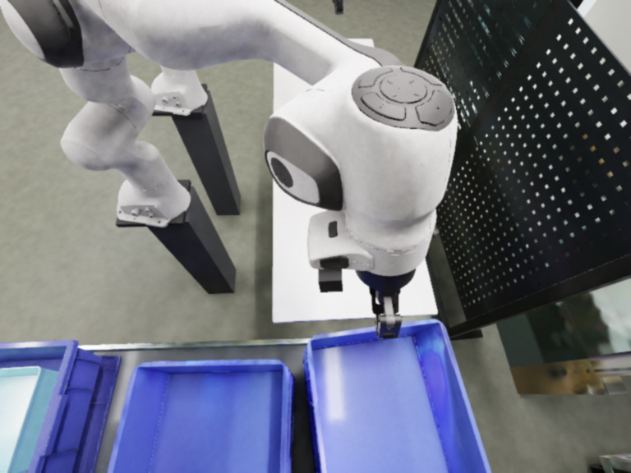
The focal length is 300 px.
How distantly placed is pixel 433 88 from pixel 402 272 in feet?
0.57

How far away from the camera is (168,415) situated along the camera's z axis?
73.3 cm

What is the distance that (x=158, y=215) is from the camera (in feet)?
3.10

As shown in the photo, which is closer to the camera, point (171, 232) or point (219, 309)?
point (171, 232)

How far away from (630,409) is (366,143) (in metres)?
2.23

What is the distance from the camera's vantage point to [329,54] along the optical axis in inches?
12.81

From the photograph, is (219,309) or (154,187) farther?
(219,309)

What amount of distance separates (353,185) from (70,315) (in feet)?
6.36

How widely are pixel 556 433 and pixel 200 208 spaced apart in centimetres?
192.1

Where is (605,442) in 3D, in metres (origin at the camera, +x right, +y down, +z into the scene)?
(1.384, 0.981, 1.452)

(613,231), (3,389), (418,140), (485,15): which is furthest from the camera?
(485,15)

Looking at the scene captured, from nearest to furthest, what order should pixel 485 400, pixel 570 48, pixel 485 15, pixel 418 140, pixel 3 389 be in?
pixel 418 140
pixel 570 48
pixel 3 389
pixel 485 15
pixel 485 400

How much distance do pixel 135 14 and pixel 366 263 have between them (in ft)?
1.08

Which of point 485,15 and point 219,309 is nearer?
point 485,15

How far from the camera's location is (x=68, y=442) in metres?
0.77

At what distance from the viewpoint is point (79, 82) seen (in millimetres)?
539

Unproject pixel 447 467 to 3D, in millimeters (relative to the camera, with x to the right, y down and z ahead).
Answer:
(307, 539, 710)

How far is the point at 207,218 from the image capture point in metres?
1.20

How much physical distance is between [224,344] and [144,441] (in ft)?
1.38

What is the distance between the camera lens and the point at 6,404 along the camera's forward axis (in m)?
0.84

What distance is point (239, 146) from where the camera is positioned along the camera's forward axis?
85.69 inches

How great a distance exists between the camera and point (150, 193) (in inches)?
33.95

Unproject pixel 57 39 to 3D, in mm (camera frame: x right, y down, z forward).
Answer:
(-312, -238, 368)
